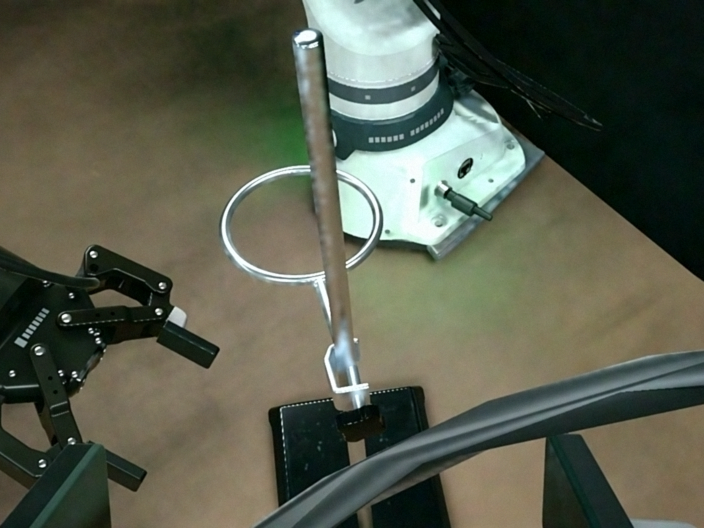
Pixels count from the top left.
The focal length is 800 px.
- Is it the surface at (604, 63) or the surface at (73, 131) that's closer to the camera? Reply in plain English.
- The surface at (604, 63) is nearer the lens.
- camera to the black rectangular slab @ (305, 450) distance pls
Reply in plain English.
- 65.9 centimetres from the camera.
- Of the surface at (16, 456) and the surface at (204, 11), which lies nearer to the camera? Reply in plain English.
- The surface at (16, 456) is the nearer one.
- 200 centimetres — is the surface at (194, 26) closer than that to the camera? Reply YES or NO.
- YES.
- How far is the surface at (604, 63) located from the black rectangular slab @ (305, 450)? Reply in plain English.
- Somewhere around 44.1 centimetres.
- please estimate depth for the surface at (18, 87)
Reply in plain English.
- It's 101.0 centimetres away.
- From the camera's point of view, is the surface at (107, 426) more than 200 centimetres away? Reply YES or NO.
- NO.
